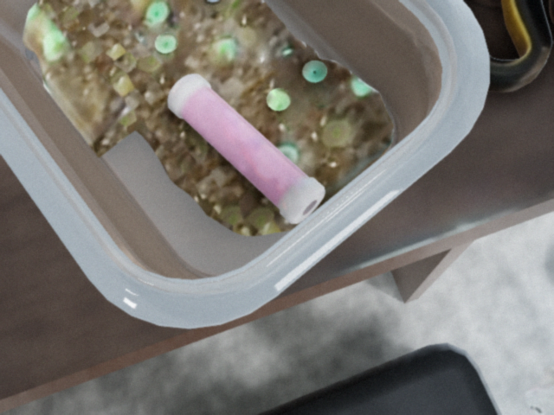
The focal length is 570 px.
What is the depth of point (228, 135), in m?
0.17
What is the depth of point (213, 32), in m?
0.19
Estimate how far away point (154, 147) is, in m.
0.18
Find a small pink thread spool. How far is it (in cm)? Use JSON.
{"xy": [204, 108], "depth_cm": 17.0}
